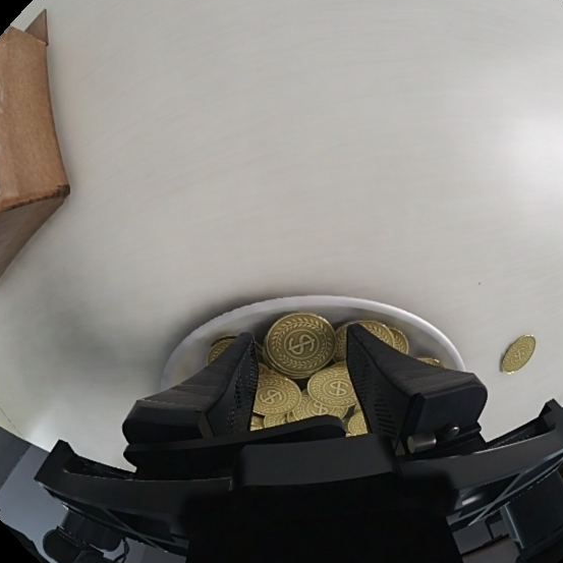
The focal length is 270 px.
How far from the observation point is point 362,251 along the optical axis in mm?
118

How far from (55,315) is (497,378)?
34.3cm

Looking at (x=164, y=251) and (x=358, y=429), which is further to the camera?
(x=358, y=429)

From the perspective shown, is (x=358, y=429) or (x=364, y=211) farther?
(x=358, y=429)

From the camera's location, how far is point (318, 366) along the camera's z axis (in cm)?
12.9

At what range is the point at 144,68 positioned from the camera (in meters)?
0.092

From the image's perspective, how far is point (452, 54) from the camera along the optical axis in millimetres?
75

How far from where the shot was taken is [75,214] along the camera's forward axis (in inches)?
4.91

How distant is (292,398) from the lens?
13.9 cm

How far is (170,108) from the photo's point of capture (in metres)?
0.101

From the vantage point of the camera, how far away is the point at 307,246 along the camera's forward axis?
0.394 ft

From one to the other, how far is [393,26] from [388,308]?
136mm

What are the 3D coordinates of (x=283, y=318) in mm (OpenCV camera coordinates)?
(1, 17, 121)

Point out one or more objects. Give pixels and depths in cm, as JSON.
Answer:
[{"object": "gold coin", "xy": [296, 332], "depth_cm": 12.3}]

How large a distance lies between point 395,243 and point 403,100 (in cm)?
6.8

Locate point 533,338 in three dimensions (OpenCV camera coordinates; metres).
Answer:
(0.178, 0.042, 0.124)

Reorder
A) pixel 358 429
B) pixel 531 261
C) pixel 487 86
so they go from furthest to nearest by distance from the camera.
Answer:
1. pixel 358 429
2. pixel 531 261
3. pixel 487 86

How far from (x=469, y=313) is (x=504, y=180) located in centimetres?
7.7
